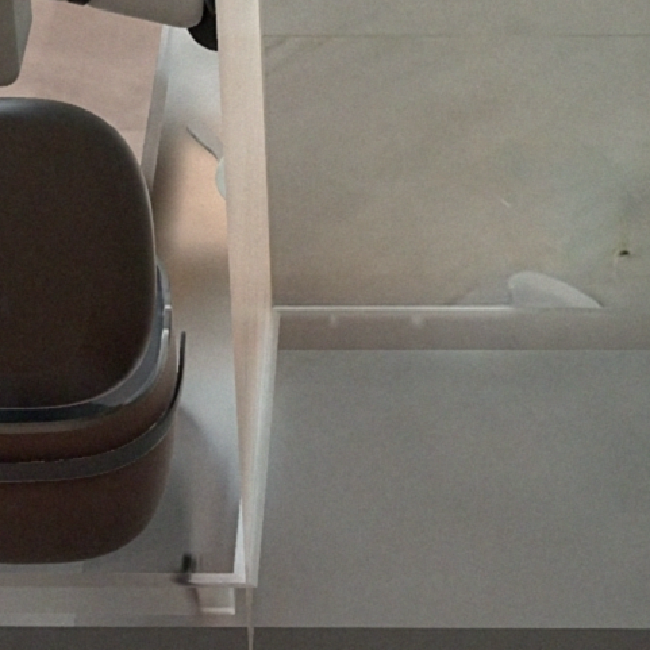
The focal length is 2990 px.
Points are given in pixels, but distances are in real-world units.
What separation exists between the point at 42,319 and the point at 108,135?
199 mm

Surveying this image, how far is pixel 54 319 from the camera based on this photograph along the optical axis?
2.83 m

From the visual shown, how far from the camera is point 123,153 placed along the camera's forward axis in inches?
108.23

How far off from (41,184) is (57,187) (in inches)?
0.59

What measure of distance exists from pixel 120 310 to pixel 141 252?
0.07 m

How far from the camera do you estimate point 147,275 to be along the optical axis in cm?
281.5

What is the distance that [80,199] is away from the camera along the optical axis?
2.75 metres

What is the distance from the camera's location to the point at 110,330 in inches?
111.63

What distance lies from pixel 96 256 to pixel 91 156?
0.11 metres

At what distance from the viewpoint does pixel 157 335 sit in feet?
9.92

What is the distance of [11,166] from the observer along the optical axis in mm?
2730

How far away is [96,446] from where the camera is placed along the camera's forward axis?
2.92 metres

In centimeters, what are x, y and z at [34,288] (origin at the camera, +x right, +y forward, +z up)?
(-27.3, 280.4, 3.4)

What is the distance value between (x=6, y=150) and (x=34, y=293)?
6.16 inches

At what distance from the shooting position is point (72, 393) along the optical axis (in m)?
2.88

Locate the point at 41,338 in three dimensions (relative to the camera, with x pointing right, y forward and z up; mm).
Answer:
(-269, 2837, -13)

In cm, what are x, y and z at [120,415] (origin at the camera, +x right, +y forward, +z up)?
(-19.9, 291.8, -8.8)

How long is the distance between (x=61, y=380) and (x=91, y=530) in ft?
0.61
